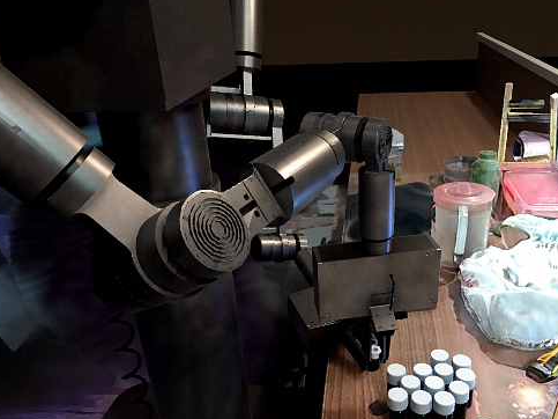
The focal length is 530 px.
The scene depth at the plastic jug at pixel (x=449, y=233) is 994 millimeters.
The scene depth at the white plastic bag at pixel (x=535, y=300) is 745 millimeters.
The scene depth at pixel (x=396, y=188) is 1307 millimeters.
The scene depth at the yellow box cutter at pixel (x=557, y=358) is 748 millimeters.
The scene depth at pixel (x=266, y=387) is 1242 millimeters.
The scene depth at pixel (x=242, y=186) is 442 millimeters.
Depth-wise, of pixel (x=44, y=122) and pixel (x=281, y=161), the nearer is pixel (x=44, y=122).
In the real scene, the yellow box cutter at pixel (x=557, y=358) and the plastic jug at pixel (x=449, y=233) are separated by 315 millimeters, point to point.
